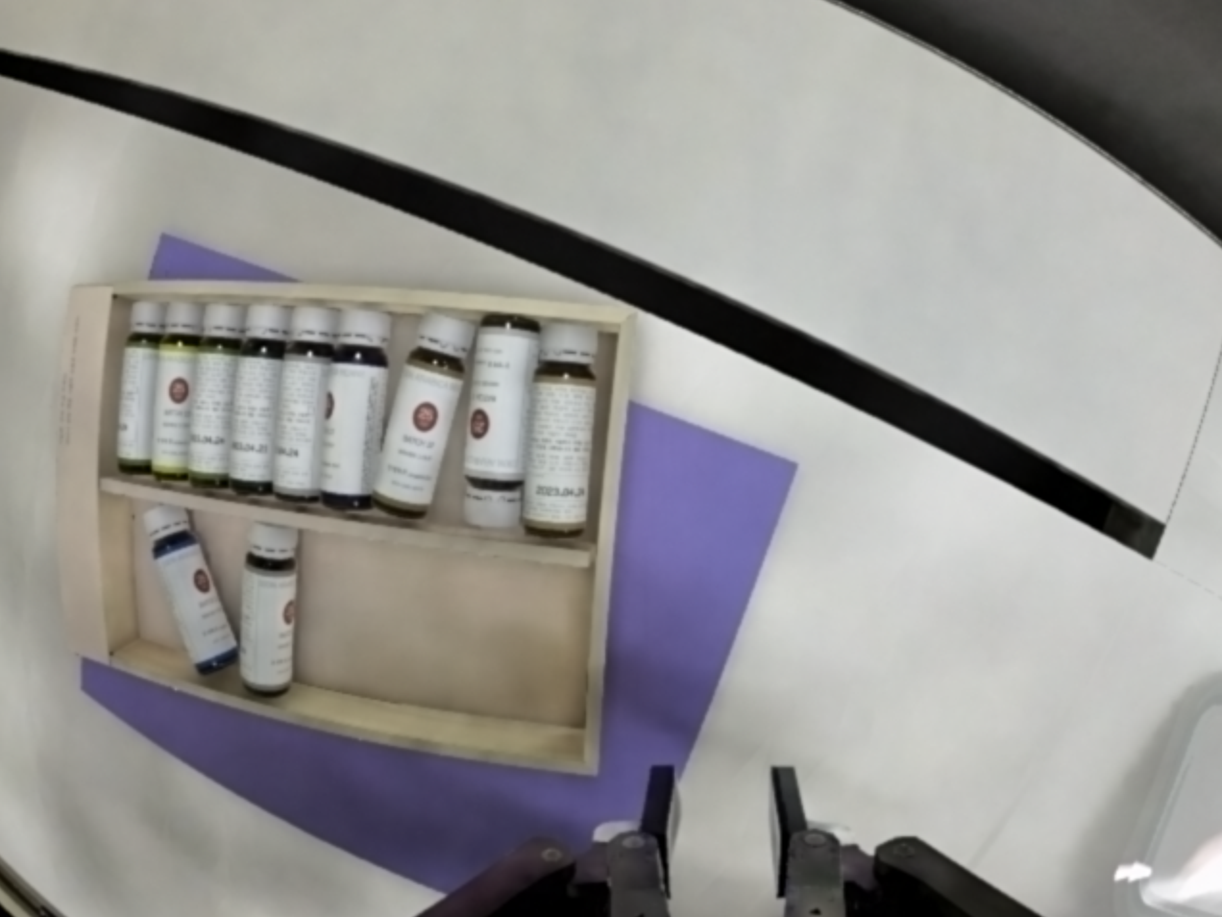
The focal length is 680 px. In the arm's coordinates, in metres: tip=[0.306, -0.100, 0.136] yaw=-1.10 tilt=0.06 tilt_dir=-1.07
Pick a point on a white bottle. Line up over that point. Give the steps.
White bottle: at (342, 427)
Where the gripper would land: (705, 677)
Error right in the image ≈ -0.140 m
Error up in the image ≈ 0.106 m
Image right, in the arm's axes = (cos(yaw), sin(yaw)) = (cos(-1.10), sin(-1.10)) = (0.454, -0.891)
Image up, in the arm's axes = (-sin(yaw), cos(yaw)) = (0.891, 0.454)
Move = error right × image right + error up × image up = -0.140 × (0.454, -0.891) + 0.106 × (0.891, 0.454) = (0.031, 0.173) m
New position = tip + move = (0.306, -0.100) + (0.031, 0.173) = (0.337, 0.073) m
Length of the move = √(0.031² + 0.173²) = 0.176 m
Lined up before the move (within 0.02 m)? 0.176 ≥ 0.02, so no
